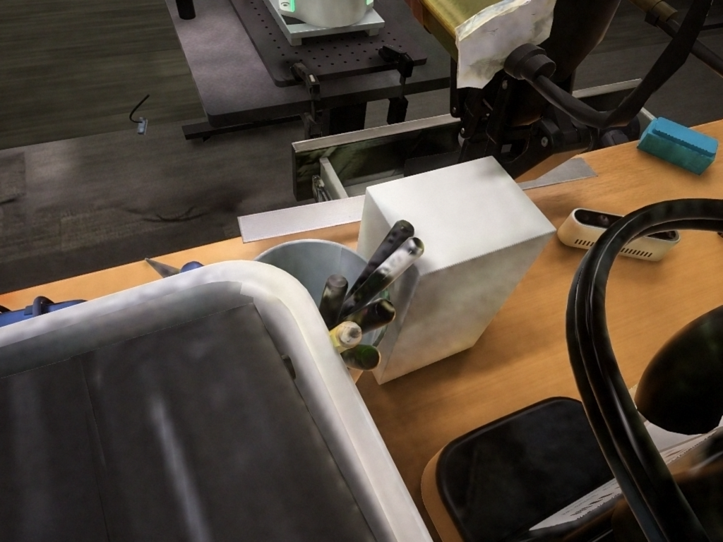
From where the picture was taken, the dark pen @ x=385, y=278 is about 180 millimetres away.
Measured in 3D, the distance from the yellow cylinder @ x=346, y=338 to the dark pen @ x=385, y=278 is 70 millimetres.
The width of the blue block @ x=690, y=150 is 38 millimetres.
